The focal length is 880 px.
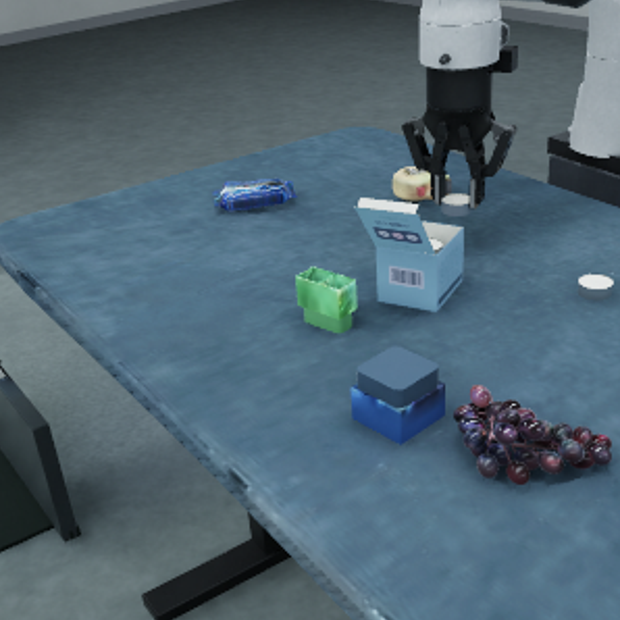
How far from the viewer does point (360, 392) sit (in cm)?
80.6

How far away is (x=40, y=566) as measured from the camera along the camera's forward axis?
1.760 meters

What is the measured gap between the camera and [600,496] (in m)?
0.714

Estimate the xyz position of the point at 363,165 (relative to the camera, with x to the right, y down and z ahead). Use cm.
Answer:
(8.6, -23.5, 145.8)

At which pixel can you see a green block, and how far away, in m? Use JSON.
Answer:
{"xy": [329, 296], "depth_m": 0.956}

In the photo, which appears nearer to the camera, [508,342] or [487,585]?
[487,585]

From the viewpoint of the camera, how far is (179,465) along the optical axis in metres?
2.024

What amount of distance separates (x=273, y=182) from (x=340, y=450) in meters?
0.611

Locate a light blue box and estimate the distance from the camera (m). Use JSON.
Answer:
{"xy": [423, 288], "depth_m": 0.997}

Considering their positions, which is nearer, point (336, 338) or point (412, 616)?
point (412, 616)

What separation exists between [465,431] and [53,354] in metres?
1.962

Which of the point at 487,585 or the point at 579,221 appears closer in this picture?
the point at 487,585

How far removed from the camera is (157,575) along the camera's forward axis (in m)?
1.717

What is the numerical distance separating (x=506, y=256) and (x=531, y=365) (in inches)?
10.10

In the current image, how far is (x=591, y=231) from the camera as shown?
1.166m

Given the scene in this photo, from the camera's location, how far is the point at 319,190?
1372 mm

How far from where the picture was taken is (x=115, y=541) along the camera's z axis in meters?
1.810

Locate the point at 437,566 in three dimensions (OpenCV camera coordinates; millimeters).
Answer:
(96, 194, 657)

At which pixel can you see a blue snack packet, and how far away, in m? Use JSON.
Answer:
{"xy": [275, 192], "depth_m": 1.307}

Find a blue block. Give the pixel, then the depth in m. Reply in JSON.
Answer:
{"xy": [402, 398], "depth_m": 0.774}

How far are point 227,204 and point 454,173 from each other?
0.362m
